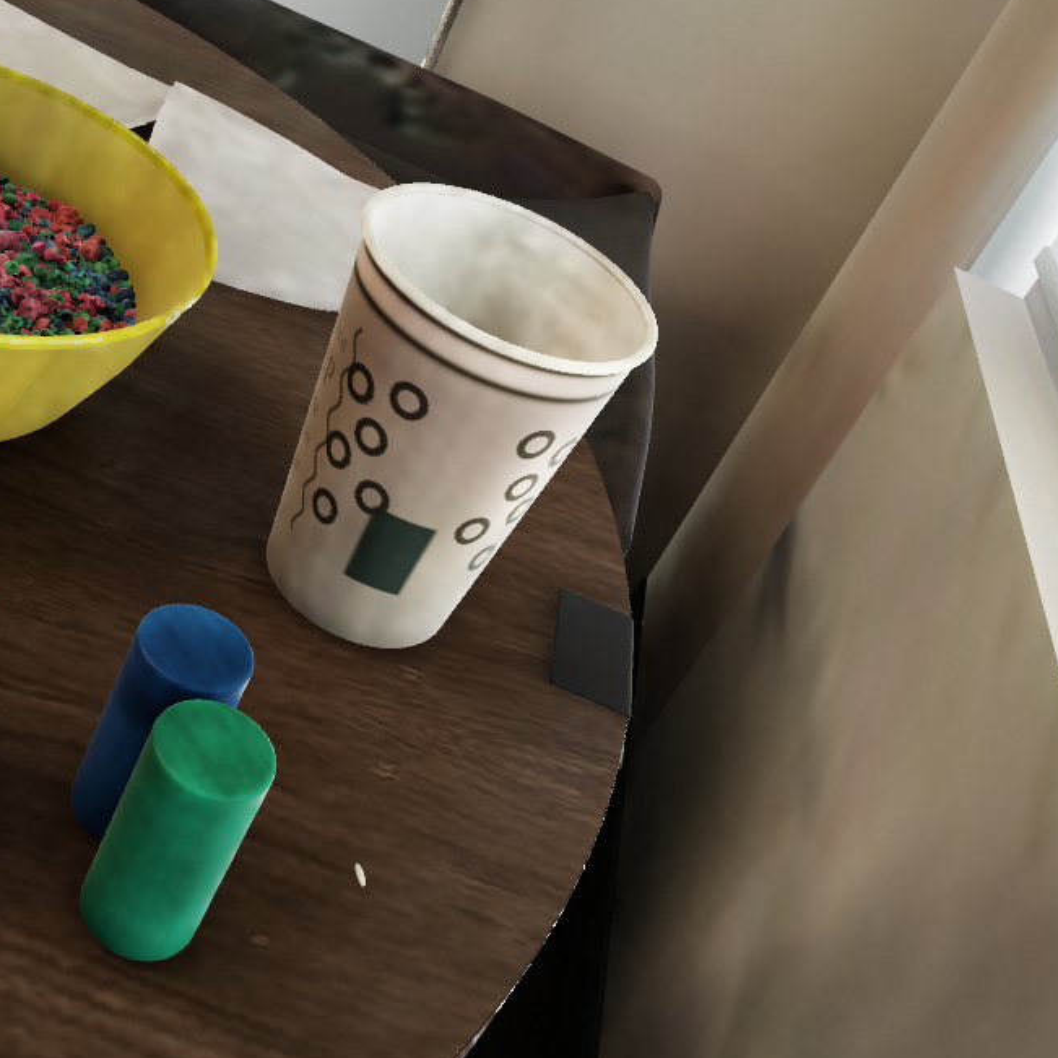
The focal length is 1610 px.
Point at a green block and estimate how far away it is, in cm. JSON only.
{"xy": [127, 893], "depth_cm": 36.1}
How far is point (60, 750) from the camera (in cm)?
41.5
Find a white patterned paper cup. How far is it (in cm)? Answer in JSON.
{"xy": [394, 543], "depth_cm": 46.6}
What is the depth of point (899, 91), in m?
1.90
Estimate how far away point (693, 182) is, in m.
2.01
